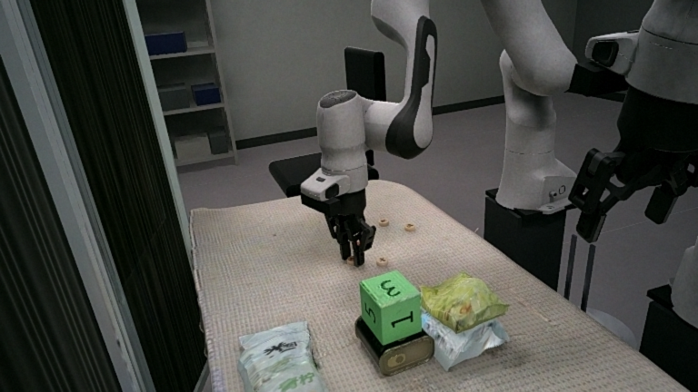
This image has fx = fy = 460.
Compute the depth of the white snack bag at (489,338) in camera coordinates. Roughly 70.0 cm.
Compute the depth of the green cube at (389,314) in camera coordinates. Roughly 64.8 cm.
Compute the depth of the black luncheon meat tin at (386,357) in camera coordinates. Roughly 66.3 cm.
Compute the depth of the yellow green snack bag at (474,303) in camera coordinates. Roughly 69.8 cm.
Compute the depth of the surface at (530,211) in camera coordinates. Roughly 110.5 cm.
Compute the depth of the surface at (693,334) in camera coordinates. Roughly 72.0 cm.
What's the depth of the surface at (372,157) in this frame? Roughly 228.5 cm.
